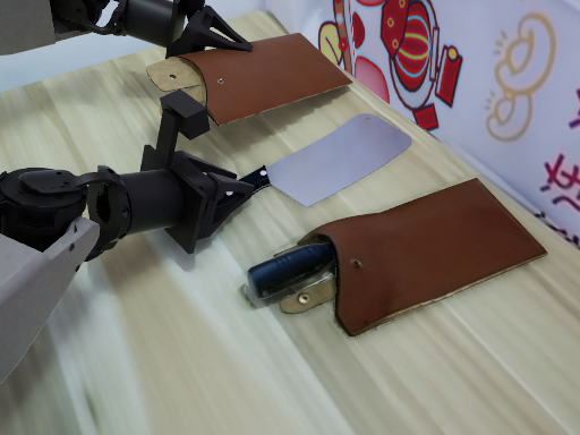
The direct distance between the point at [312, 248] and the brown leather blade guard at [259, 86] works out to 237 millimetres.
The cleaver at [281, 267] sits 482 millimetres from the camera.
Of the point at [312, 248] and the brown leather blade guard at [259, 86], the lower depth value goes to the point at [312, 248].
The point at [169, 127] has a depth from the camera of 464 millimetres.
The point at [264, 102] lies at roughly 620 millimetres from the camera.
By my estimate, the point at [358, 276] is 484 millimetres from the camera.
Measured point to point, the point at [33, 271] and the cleaver at [281, 267] are 207 millimetres apart.
The point at [33, 271] and the point at [5, 0] differ in depth, and the closer of them is the point at [33, 271].
